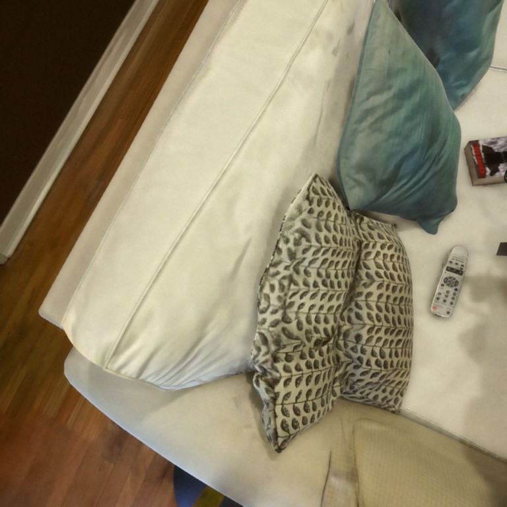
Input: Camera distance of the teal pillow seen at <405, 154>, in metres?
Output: Approximately 0.623 m.
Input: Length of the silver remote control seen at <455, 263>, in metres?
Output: Roughly 0.169 m at its longest.
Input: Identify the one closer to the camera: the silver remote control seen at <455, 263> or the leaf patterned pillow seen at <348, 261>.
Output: the leaf patterned pillow
